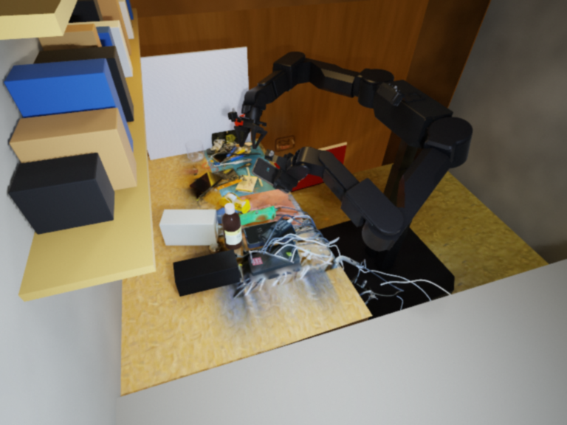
In terms of distance from the camera, does the black rectangular box near (187,278) exceed the white rectangular box near (196,234)? -> nope
From this vantage point, how far off is the black rectangular electronics near (251,243), in centimeters? -> Its depth is about 105.8 centimeters.
Give me the depth of the spot at (264,171). In centimeters, please. -> The spot at (264,171) sits about 115.4 centimeters away.
depth check: the spot at (542,356) vs the spot at (455,9), which is farther -> It's the spot at (455,9).
